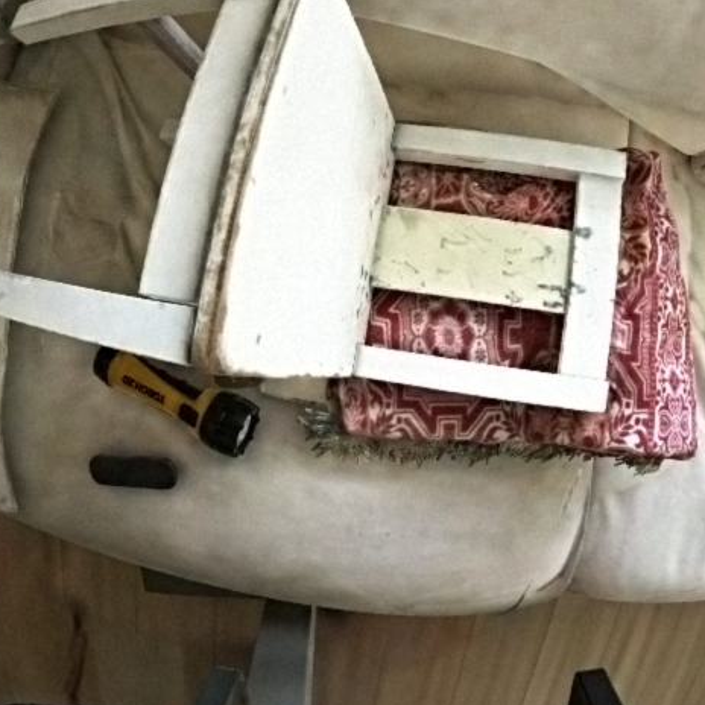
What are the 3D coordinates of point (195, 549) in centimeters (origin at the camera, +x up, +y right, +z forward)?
(-23.7, -19.2, 58.8)

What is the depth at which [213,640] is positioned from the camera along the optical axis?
1062 millimetres

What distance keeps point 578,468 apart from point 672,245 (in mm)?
308

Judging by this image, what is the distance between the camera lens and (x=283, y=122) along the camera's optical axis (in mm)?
274

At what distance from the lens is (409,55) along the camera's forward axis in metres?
0.629

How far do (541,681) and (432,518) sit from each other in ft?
2.912

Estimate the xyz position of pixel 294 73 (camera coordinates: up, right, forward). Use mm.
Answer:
(159, -37, 272)

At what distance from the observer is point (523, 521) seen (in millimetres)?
606

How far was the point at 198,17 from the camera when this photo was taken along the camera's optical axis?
61.4cm

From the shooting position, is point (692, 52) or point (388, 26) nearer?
point (692, 52)

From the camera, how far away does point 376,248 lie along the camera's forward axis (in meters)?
0.512

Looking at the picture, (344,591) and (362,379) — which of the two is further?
(344,591)

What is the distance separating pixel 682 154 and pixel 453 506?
617mm

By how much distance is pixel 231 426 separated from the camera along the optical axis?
21.02 inches

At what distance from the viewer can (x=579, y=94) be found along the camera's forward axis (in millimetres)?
637

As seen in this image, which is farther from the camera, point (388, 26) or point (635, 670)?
point (635, 670)

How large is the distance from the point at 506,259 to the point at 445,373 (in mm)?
125

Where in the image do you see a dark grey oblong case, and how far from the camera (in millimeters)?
(117,465), 558 millimeters

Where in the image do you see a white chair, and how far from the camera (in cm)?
(289, 287), 32.6 cm
